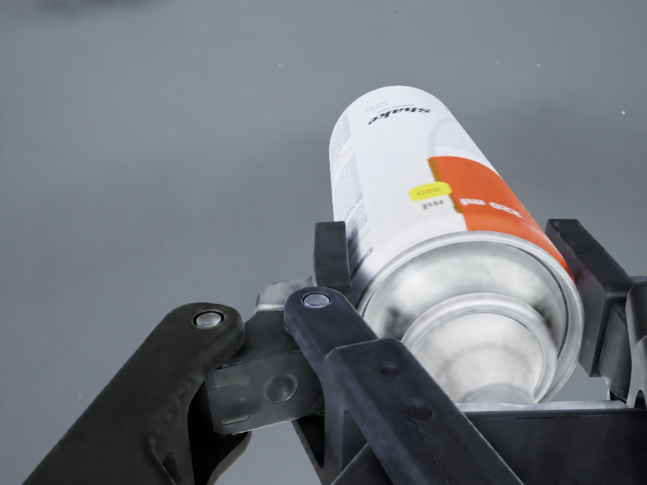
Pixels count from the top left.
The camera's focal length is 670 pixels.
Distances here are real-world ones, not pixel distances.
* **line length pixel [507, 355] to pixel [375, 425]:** 5 centimetres
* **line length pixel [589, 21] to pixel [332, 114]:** 14 centimetres
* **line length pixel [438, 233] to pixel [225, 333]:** 5 centimetres
